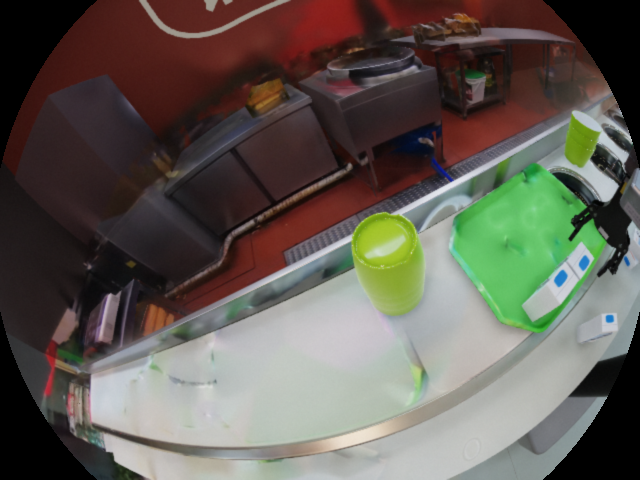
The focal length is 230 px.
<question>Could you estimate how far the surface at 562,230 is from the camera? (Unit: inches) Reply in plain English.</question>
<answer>It's about 11.5 in away.</answer>
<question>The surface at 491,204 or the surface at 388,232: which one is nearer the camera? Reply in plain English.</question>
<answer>The surface at 388,232 is in front.</answer>
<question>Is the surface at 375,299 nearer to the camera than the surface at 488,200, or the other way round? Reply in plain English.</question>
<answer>The closer one is the surface at 375,299.</answer>
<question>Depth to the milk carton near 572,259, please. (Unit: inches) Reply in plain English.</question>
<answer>Roughly 7.5 in from the viewpoint.</answer>
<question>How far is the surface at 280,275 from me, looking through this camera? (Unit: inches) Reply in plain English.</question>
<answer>Looks like 16.7 in.</answer>
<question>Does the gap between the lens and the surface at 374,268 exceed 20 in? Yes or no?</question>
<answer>no</answer>
